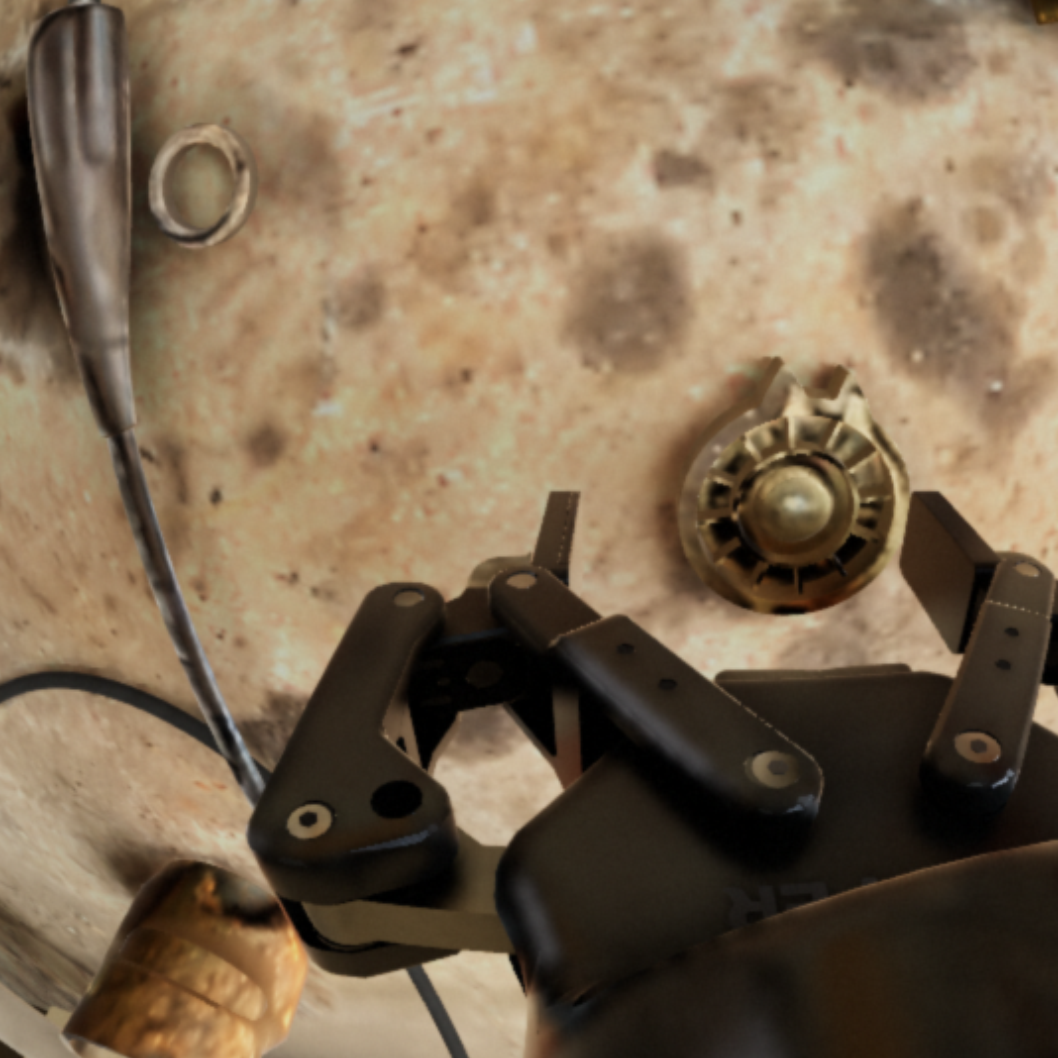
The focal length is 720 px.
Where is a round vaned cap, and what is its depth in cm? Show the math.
Pixel: (801, 522)
Edges: (709, 588), (873, 416)
Size in the image = √((873 − 709)² + (588 − 416)²) = 238 px
Real size ≈ 6.6 cm
Distance = focal length × real size ÷ size in the image = 720 × 6.6 ÷ 238 = 20.0 cm
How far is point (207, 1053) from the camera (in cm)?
18.8
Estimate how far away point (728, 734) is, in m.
0.08
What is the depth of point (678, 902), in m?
0.06
